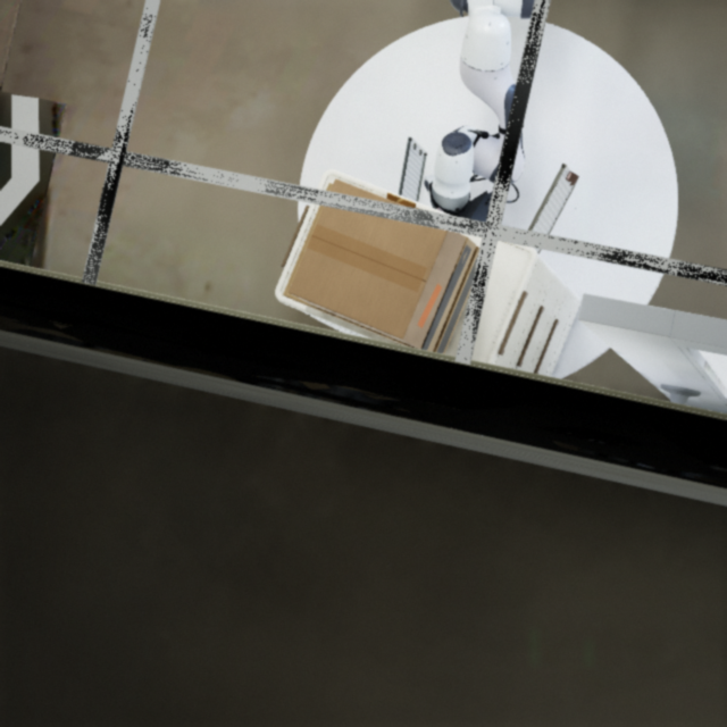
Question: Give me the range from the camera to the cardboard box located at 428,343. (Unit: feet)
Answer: 14.7

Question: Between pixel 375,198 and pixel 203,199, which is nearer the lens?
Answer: pixel 375,198

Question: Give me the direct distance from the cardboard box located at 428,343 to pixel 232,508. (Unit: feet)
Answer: 6.4

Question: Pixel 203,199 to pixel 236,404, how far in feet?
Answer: 1.9

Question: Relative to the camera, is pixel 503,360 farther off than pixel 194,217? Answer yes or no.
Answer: no

